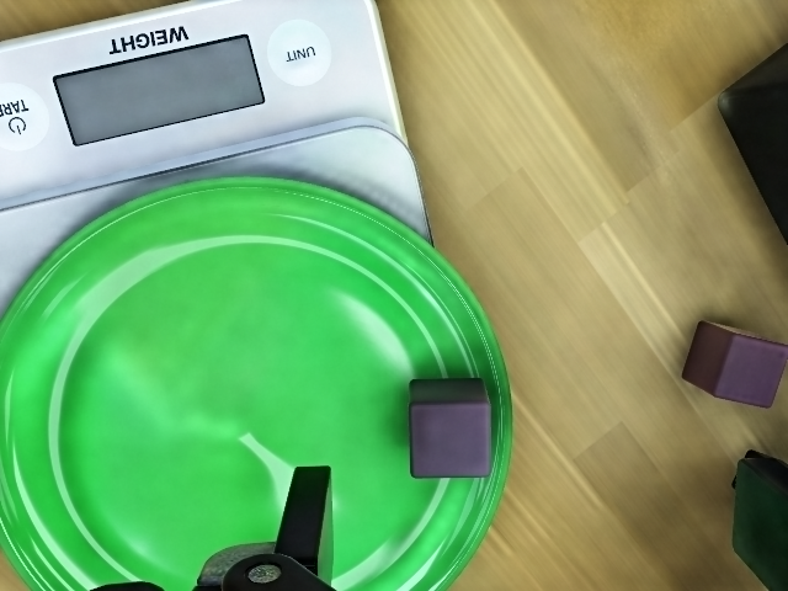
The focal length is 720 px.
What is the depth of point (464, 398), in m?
0.225
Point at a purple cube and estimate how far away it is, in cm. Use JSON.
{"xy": [466, 440], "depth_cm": 22.4}
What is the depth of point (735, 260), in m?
0.291
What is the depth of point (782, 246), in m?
0.293
